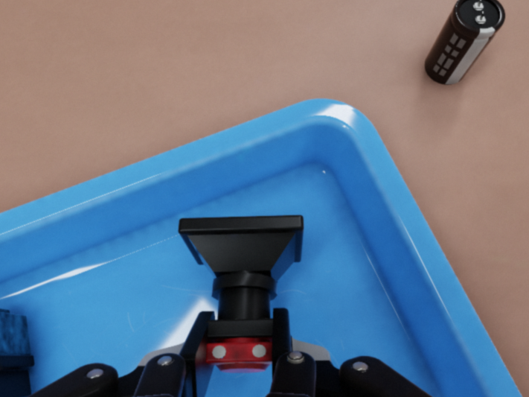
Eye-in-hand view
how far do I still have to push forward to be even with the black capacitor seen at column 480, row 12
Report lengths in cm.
It's 6.6 cm.
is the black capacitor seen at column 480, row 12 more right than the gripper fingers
yes
